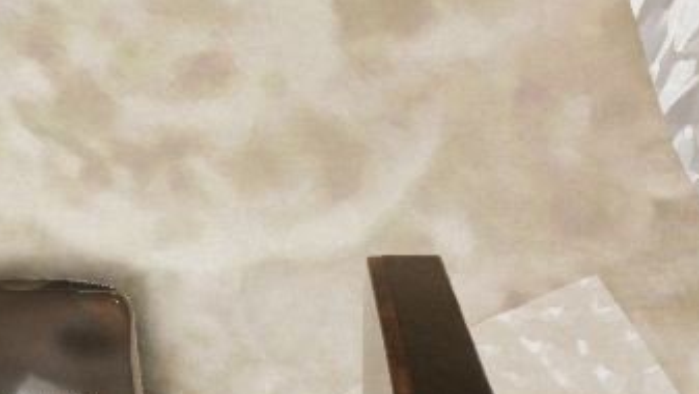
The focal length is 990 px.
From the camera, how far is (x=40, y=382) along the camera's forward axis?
20.5cm

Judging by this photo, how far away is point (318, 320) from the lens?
0.218 meters

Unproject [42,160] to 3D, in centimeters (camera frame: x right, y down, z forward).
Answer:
(-6.6, -0.8, 20.8)

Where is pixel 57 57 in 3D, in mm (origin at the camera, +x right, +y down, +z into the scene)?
(-60, -29, 201)

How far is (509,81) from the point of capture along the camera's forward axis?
20.0 centimetres

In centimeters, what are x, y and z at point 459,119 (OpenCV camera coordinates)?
(2.2, -1.6, 20.3)

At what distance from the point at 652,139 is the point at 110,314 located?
11.7cm

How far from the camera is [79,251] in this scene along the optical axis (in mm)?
215

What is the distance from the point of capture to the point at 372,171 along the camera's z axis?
20.7 cm

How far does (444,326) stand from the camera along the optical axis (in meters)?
0.072

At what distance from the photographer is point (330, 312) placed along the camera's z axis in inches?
8.55

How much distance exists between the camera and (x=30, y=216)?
0.212 metres

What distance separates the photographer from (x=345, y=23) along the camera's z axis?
0.647ft

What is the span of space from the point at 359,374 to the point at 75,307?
2.53 inches
